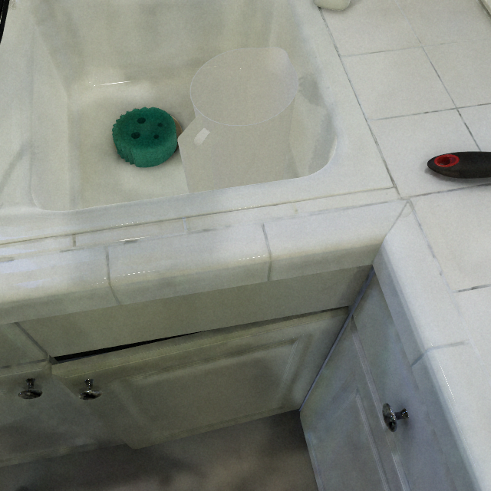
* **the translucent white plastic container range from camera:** 701 mm
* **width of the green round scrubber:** 98 mm
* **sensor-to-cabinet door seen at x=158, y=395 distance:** 829 mm
